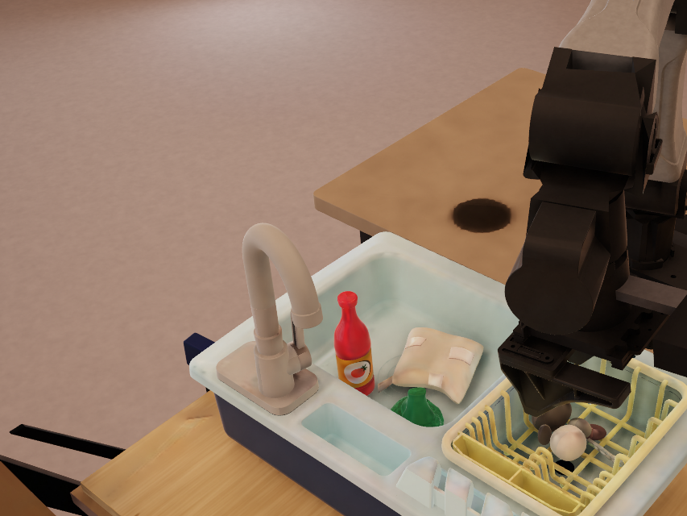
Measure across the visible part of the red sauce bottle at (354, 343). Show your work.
Actual span ≈ 3.3 cm
Edges: (334, 345), (371, 342)
Span in pixels = √((371 - 334)² + (345 - 342)²) = 37 px
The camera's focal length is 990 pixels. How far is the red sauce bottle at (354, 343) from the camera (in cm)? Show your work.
Depth = focal length · actual span / span in pixels = 990 · 3.3 / 37 = 88.3 cm
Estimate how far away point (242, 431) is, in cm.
86.5
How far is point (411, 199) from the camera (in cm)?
126.4
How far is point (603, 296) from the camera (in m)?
0.691
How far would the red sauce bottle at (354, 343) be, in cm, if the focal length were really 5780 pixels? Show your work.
Depth = focal length · actual span / span in pixels = 5780 · 3.3 / 37 = 515.5 cm
